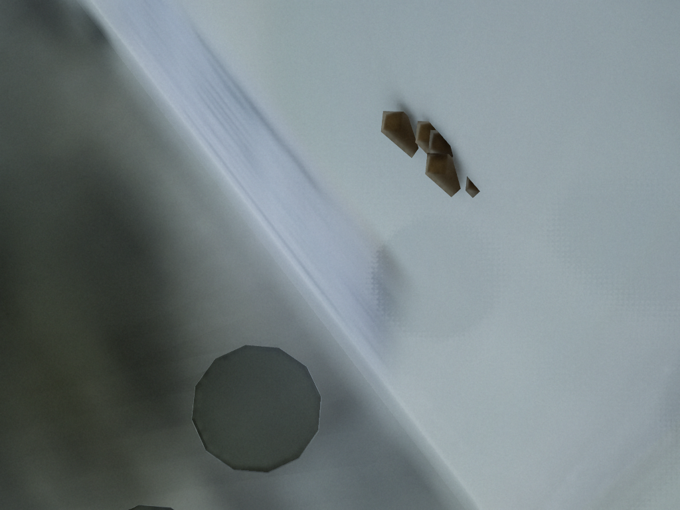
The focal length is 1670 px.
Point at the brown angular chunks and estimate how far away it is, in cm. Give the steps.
Location: (437, 151)
Endpoints: (388, 110), (457, 177)
Apparent size = √((457 − 388)² + (177 − 110)²) = 96 px
True size ≈ 1.3 cm
Distance = focal length × true size / apparent size = 1670 × 1.3 / 96 = 22.6 cm
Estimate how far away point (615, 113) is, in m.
0.158
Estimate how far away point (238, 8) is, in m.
0.270
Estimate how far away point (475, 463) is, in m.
0.341
